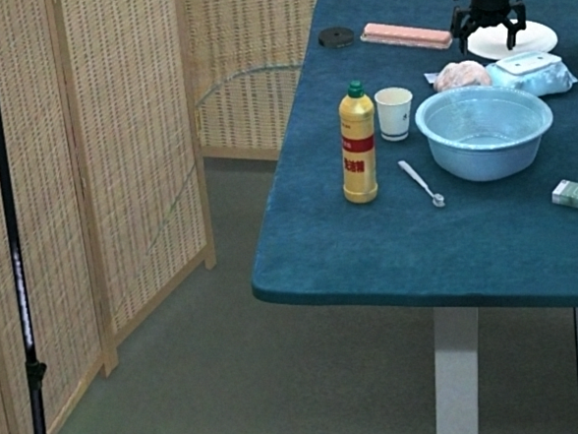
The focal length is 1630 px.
depth of the pink long case at [391, 35] From the look of it, the pink long case at [391, 35] is 3.63 m from the camera.
camera to the yellow bottle at [354, 117] distance pls In this image, the depth of the yellow bottle at [354, 117] is roughly 2.95 m.
What distance is pixel [99, 20] from the camera at? Pixel [99, 20] sits 3.62 m from the camera.
Give me the range from the camera to the paper cup at [399, 104]. The paper cup at [399, 104] has a depth from the camera of 3.20 m.
farther from camera: pixel [205, 245] or the blue basin at [480, 134]? Comparing the blue basin at [480, 134] and pixel [205, 245], the more distant object is pixel [205, 245].
